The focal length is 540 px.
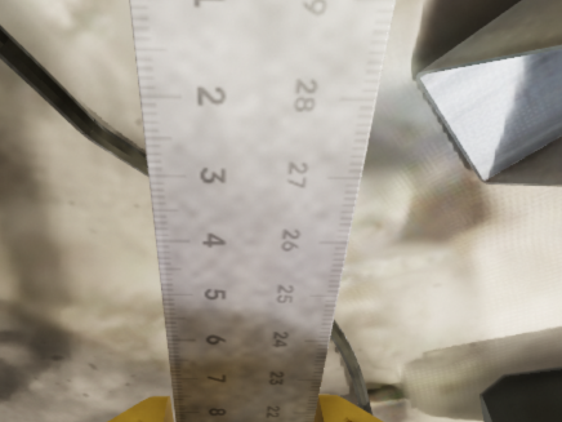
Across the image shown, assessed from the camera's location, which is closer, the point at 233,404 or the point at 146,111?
the point at 146,111

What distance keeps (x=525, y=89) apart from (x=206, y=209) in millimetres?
149

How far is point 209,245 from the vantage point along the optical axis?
6.9cm

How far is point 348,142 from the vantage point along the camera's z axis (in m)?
0.060

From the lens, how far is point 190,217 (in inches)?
2.58

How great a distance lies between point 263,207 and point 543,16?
0.124m

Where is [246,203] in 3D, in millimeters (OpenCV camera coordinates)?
(-4, -1, 65)

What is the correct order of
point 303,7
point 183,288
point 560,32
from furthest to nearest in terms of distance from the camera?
point 560,32
point 183,288
point 303,7

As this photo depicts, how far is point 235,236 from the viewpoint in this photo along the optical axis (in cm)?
6.8

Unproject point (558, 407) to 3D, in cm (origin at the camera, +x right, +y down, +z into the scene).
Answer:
(12.2, 8.7, 25.0)

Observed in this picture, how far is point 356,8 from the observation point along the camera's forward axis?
0.168ft

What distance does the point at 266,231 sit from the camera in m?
0.068

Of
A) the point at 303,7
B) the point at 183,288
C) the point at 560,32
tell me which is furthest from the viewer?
the point at 560,32

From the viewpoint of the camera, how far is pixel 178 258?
0.229 feet

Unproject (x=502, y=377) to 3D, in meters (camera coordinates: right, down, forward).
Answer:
(0.107, 0.082, 0.274)

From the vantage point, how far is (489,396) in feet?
0.881

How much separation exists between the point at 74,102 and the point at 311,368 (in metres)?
0.110

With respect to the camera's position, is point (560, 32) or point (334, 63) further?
point (560, 32)

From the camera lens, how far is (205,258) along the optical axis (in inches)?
2.76

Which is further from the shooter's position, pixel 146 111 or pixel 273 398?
pixel 273 398

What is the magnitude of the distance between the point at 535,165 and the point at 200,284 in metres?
0.154

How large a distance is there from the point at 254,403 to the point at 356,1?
67 mm
